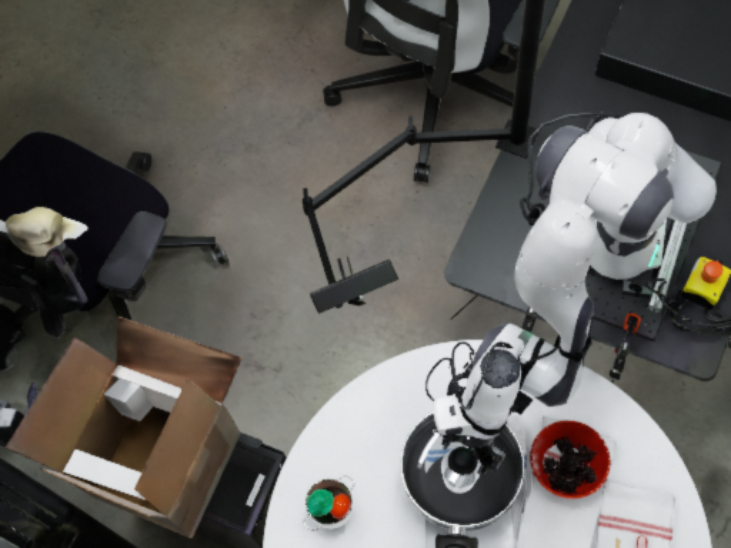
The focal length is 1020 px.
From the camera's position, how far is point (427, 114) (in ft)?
10.448

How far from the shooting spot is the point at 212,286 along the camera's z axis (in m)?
3.106

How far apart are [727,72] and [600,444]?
87.3 centimetres

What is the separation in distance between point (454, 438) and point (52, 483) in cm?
144.6

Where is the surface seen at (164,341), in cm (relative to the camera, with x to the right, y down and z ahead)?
(-41.9, 14.2, 214.1)

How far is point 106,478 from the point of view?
6.966 feet

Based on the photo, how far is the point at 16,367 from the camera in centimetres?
303.1

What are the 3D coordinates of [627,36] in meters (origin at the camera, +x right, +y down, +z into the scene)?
(0.593, -0.538, 2.319)

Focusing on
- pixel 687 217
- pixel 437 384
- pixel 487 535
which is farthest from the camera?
pixel 437 384

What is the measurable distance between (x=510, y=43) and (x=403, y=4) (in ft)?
0.995

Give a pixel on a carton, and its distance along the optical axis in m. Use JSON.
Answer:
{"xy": [142, 414], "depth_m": 2.292}

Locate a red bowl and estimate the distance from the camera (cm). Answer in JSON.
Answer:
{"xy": [584, 437], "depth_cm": 212.5}

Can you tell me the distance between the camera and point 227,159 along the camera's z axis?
3284mm

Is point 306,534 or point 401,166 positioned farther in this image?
point 401,166

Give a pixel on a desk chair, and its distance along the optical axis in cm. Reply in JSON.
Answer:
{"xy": [59, 224], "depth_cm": 230.9}

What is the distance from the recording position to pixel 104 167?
281.4cm

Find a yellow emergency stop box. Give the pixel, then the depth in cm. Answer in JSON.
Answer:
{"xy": [703, 293], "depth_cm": 209.5}

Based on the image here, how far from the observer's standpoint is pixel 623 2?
2359 millimetres

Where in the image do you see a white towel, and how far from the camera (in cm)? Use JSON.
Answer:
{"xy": [641, 511], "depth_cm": 207.9}

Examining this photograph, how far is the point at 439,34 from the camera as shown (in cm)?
275.7

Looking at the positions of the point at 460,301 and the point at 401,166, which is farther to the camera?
the point at 401,166

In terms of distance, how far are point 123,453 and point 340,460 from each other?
0.570 m
